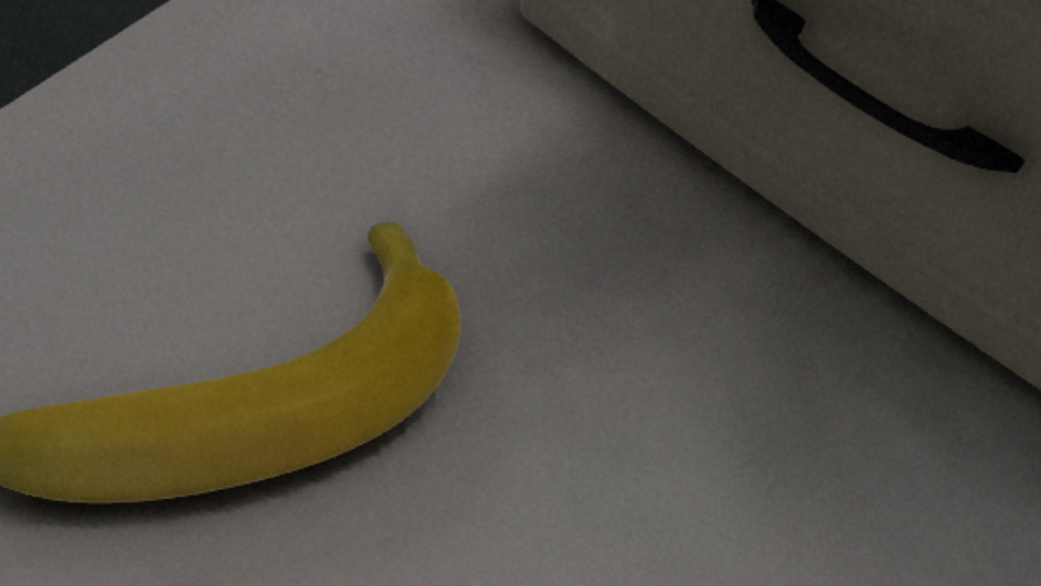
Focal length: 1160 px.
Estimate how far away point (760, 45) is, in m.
0.515
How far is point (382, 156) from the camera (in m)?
0.540
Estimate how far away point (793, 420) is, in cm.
48.2
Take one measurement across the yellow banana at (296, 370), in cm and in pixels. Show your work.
True size ≈ 16.7 cm
Opposite edges: (42, 497), (453, 292)
Apparent size = sqrt((453 - 42)^2 + (497 - 292)^2) = 459 px
